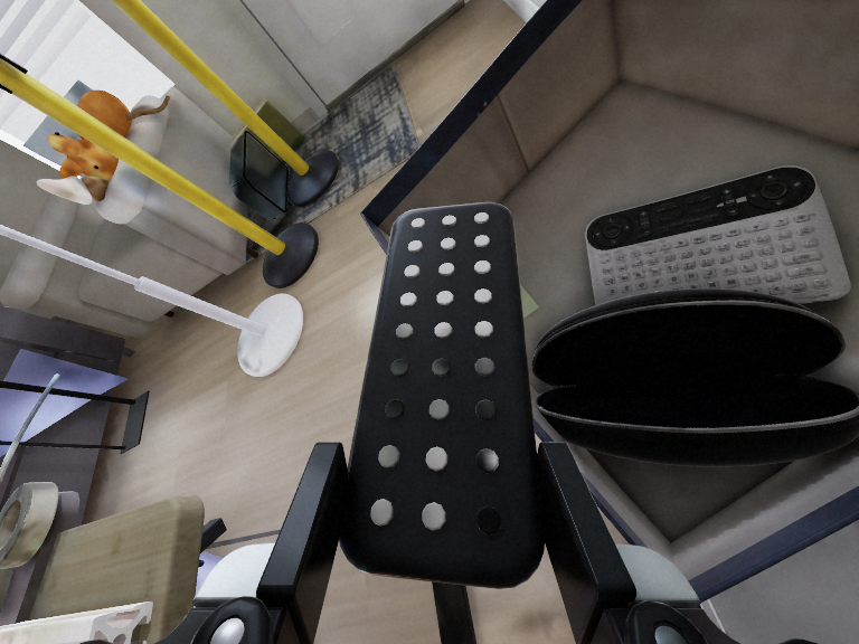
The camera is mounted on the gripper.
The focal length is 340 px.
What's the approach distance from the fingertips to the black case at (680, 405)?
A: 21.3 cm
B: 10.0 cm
B: 10.0 cm

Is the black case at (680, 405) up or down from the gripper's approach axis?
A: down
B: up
A: down

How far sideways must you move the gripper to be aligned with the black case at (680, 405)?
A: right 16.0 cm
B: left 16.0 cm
A: right 16.0 cm

